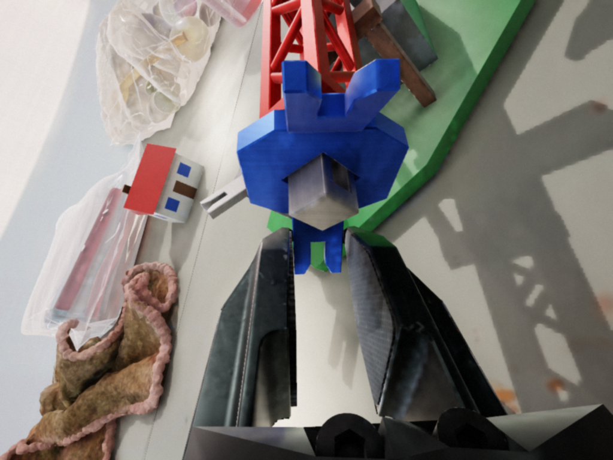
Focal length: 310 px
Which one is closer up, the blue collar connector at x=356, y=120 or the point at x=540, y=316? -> the blue collar connector at x=356, y=120
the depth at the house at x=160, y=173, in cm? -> 31.0 cm
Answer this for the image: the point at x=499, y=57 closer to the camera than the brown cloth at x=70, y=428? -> yes
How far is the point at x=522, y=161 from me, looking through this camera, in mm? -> 116 mm
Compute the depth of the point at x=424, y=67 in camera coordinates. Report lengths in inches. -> 5.8 in
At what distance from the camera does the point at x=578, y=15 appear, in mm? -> 117 mm
